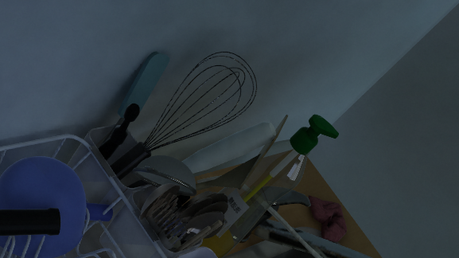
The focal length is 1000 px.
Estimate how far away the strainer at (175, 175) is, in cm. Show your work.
Physical size ~ 7.1 cm
Edges: (139, 163), (195, 182)
Size in the image = sqrt((195 - 139)**2 + (182 - 163)**2) = 59 px
Distance = focal length * physical size / size in the image = 1000 * 7.1 / 59 = 120.3 cm
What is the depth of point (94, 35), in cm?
110.0
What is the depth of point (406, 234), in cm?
213.5
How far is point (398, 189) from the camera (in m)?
2.125
